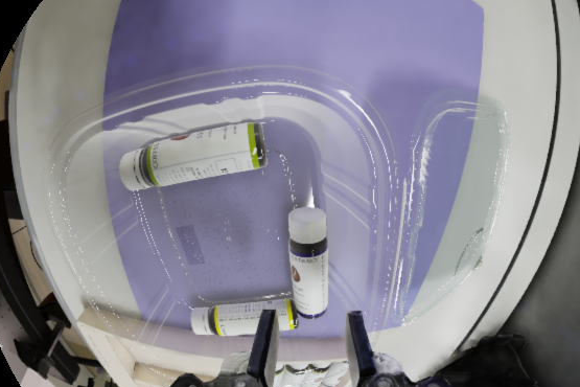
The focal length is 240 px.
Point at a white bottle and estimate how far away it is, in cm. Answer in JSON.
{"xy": [314, 305], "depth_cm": 14.7}
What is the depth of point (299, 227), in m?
0.12
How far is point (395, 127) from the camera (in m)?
0.14
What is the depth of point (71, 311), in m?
0.14
